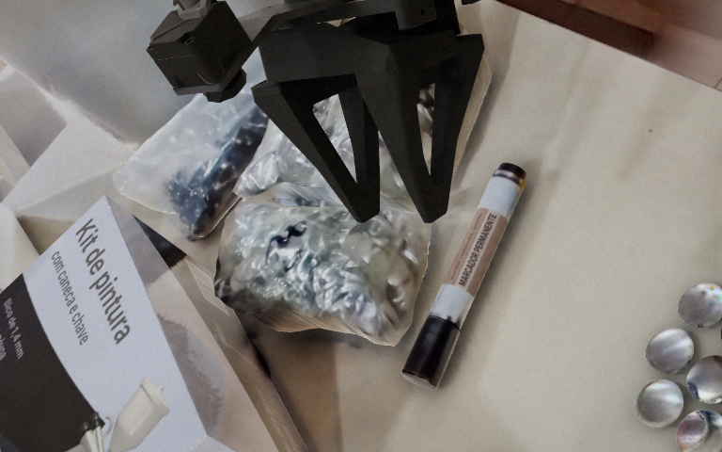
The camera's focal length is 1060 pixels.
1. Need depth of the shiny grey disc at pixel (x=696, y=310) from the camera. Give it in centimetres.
46.5 cm
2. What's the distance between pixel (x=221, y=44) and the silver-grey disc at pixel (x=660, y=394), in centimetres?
23.7 cm
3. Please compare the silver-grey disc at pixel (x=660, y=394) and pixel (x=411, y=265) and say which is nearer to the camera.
the silver-grey disc at pixel (x=660, y=394)
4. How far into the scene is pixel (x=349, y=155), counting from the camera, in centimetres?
57.9 cm
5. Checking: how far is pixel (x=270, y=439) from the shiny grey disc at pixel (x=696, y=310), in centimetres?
21.5 cm
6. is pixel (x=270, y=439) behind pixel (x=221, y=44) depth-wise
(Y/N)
Y
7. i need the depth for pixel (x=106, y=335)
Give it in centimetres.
55.7 cm
